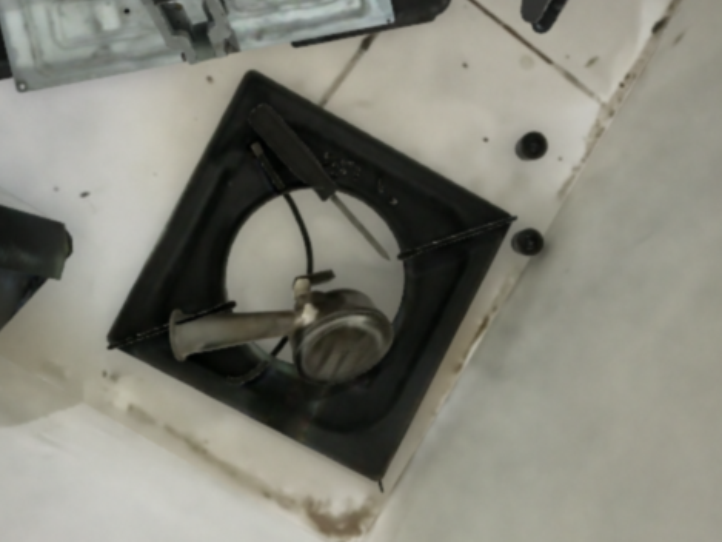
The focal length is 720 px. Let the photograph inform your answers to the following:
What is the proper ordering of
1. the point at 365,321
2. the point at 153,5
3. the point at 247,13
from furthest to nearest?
the point at 247,13 > the point at 365,321 > the point at 153,5

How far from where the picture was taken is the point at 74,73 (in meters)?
0.492

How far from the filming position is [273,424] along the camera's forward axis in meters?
0.505

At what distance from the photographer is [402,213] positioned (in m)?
0.523

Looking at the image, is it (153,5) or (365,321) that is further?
(365,321)

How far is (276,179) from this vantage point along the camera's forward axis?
503 millimetres

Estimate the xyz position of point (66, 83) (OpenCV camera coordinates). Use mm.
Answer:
(-202, -128, 492)

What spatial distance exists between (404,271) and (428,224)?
4.4cm

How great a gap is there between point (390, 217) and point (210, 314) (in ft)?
0.472

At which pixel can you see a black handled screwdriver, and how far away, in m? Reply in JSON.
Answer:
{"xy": [287, 150], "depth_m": 0.495}

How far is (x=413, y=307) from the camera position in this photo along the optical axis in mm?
525

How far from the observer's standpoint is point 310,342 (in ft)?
1.507

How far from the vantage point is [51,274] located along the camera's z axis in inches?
17.84

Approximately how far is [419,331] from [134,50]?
281mm

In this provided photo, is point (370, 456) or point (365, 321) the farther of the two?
point (370, 456)

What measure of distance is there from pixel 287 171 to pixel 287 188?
0.058ft

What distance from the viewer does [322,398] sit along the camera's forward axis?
51.8cm

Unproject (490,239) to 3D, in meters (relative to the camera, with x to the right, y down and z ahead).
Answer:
(0.094, -0.023, 0.522)

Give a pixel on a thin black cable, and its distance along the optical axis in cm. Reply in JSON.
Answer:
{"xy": [310, 254], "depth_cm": 51.2}
